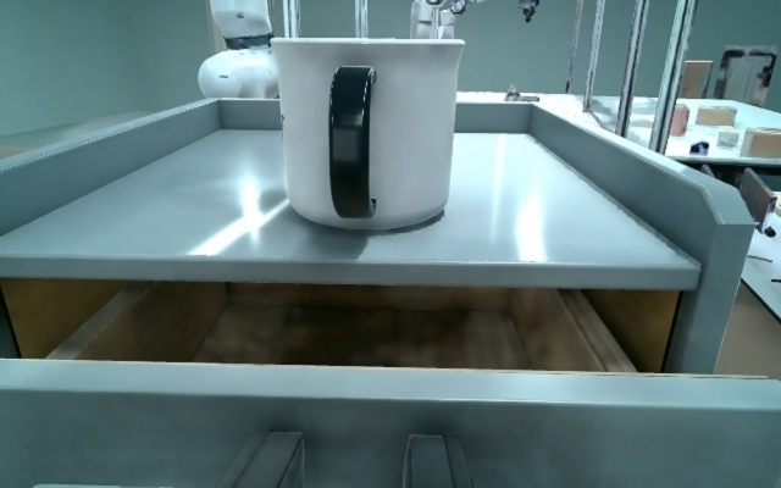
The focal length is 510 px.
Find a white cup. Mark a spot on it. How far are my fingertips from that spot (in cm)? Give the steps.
Where the fingertips would meet: at (356, 459), depth ≈ 16.5 cm
White cup: at (350, 138), depth ≈ 19.6 cm
Ahead = object depth - fingertip depth = 19.6 - 16.5 = 3.1 cm
Right of the fingertips ≈ -0.4 cm
Down from the fingertips ≈ -10.9 cm
Straight-line distance = sqrt(ahead^2 + right^2 + down^2) = sqrt(3.1^2 + (-0.4)^2 + (-10.9)^2) = 11.3 cm
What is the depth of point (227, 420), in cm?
16.5
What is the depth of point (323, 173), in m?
0.240
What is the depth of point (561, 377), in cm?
17.1
